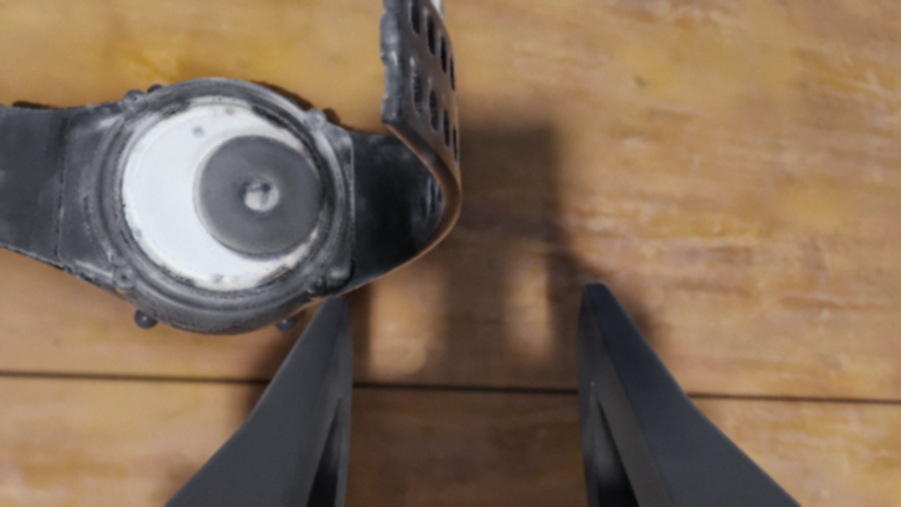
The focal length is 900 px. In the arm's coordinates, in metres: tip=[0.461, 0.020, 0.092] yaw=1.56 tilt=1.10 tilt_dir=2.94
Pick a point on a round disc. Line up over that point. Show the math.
Round disc: pixel (258, 209)
Going straight down, the gripper lands at: (385, 358)
Offset right in the image ≈ -0.028 m
Offset up in the image ≈ 0.023 m
Image right, in the arm's axes = (cos(yaw), sin(yaw)) = (cos(1.56), sin(1.56)) = (0.011, 1.000)
Image up, in the arm's axes = (-sin(yaw), cos(yaw)) = (-1.000, 0.011)
Move = offset right * image right + offset up * image up = -0.028 * (0.011, 1.000) + 0.023 * (-1.000, 0.011) = (-0.023, -0.028) m
Goal = tip + move = (0.461, 0.020) + (-0.023, -0.028) = (0.438, -0.008) m
Length of the move = sqrt((-0.023)^2 + (-0.028)^2) = 0.036 m
Lined up to begin with (within 0.02 m)? 0.036 >= 0.02, so no
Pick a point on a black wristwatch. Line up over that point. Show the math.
Black wristwatch: pixel (75, 203)
Going straight down, the gripper lands at: (385, 358)
Offset right in the image ≈ -0.059 m
Offset up in the image ≈ 0.021 m
Image right, in the arm's axes = (cos(yaw), sin(yaw)) = (cos(1.56), sin(1.56)) = (0.011, 1.000)
Image up, in the arm's axes = (-sin(yaw), cos(yaw)) = (-1.000, 0.011)
Move = offset right * image right + offset up * image up = -0.059 * (0.011, 1.000) + 0.021 * (-1.000, 0.011) = (-0.022, -0.059) m
Goal = tip + move = (0.461, 0.020) + (-0.022, -0.059) = (0.439, -0.039) m
Length of the move = sqrt((-0.022)^2 + (-0.059)^2) = 0.063 m
Lined up to begin with (within 0.02 m)? 0.063 >= 0.02, so no
